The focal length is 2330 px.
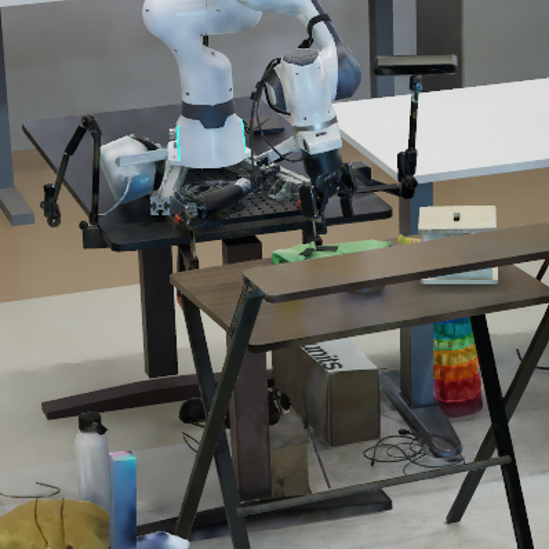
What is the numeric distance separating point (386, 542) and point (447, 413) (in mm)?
704

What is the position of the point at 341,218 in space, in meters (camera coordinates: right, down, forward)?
(0.139, -0.116, 4.843)

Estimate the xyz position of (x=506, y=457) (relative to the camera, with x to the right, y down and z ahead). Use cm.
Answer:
(46.8, 36.8, 469.3)

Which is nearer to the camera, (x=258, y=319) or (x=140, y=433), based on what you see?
(x=258, y=319)

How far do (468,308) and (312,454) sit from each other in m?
1.20

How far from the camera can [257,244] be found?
16.039 feet

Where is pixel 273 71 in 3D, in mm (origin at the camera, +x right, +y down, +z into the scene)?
(-1, -390, 4461)

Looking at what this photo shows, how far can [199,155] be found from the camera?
5.02 meters

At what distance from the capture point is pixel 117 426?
567.2 cm

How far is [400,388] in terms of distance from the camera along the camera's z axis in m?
5.67

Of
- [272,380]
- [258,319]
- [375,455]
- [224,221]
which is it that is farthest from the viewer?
[272,380]

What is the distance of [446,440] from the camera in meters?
5.44

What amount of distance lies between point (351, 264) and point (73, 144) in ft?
2.62

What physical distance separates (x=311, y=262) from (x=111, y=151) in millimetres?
768

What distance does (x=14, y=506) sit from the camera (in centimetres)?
525.7

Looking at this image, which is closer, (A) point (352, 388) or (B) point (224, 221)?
(B) point (224, 221)

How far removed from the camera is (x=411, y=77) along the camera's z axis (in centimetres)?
489.6

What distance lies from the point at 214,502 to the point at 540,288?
1.13 m

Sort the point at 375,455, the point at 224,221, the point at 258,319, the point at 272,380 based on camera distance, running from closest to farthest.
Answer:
the point at 258,319 → the point at 224,221 → the point at 375,455 → the point at 272,380

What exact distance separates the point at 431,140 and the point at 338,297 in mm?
1019

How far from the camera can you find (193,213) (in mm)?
4804

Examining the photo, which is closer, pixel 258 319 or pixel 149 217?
pixel 258 319

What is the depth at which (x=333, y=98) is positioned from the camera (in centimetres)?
449.2
